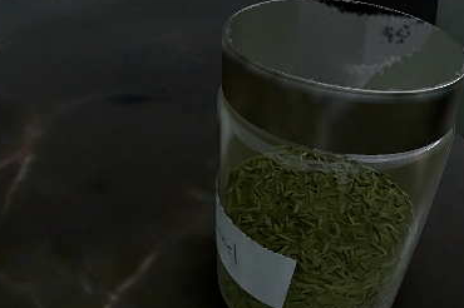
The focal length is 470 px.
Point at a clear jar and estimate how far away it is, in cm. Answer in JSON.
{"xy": [291, 243], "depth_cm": 13.9}
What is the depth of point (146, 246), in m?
0.22
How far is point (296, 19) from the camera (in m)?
0.15
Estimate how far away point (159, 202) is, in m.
0.24
